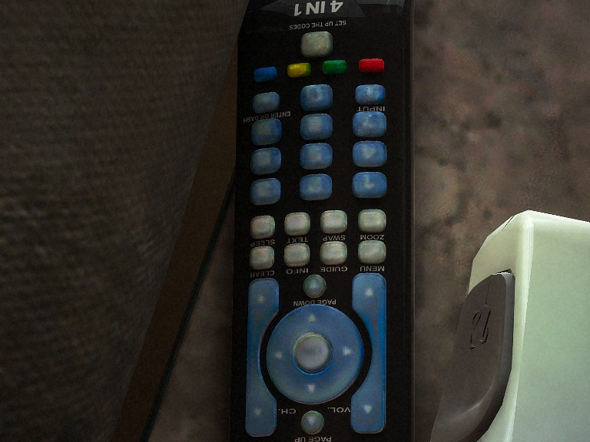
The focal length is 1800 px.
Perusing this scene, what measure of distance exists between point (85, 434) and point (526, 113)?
161mm

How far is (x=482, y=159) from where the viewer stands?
50.0 cm

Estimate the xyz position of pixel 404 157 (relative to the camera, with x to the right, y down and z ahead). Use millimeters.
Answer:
(29, -17, 471)

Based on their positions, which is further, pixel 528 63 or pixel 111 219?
pixel 528 63

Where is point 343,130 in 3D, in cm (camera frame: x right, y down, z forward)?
(1.3, -2.4, 47.4)

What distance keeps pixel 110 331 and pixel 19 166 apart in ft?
0.179

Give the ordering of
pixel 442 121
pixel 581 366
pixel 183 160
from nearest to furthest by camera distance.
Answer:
pixel 581 366 → pixel 183 160 → pixel 442 121

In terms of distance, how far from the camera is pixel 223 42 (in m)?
0.454

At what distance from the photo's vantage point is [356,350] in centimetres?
45.8

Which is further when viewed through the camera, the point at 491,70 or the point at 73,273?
the point at 491,70

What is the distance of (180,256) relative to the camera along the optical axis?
1.061m

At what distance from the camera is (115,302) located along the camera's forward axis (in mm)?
420

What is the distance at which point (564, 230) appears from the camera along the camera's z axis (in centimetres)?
28.9

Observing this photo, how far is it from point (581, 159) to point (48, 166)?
172 mm

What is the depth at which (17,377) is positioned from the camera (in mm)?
388

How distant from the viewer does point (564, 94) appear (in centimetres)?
50.4

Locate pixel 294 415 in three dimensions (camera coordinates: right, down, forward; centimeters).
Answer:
(0.0, 5.0, 45.9)

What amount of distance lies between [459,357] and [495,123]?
217 millimetres

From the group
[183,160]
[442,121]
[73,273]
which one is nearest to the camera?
[73,273]

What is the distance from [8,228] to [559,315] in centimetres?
14.7

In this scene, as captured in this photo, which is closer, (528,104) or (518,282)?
(518,282)

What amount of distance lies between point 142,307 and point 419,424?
0.087m

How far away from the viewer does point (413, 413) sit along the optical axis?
45.8 centimetres
